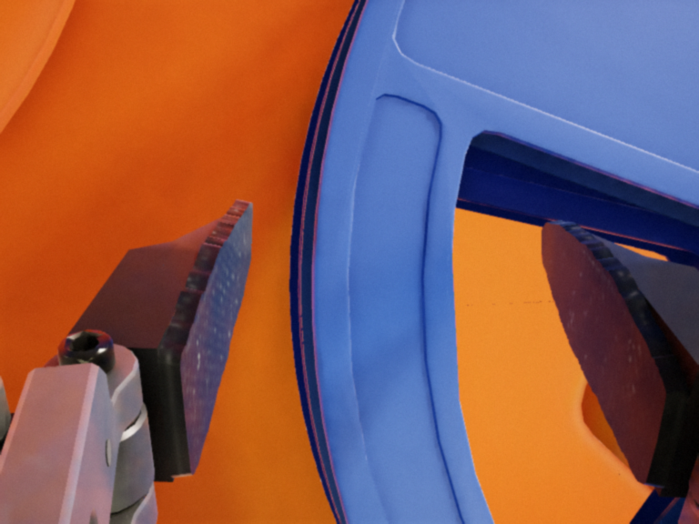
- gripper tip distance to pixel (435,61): 3.8 cm
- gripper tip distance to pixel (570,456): 10.0 cm
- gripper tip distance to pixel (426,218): 1.1 cm
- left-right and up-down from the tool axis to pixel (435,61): right: 0.9 cm, up: 2.8 cm
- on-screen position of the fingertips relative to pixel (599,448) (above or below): above
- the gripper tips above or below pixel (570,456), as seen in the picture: above
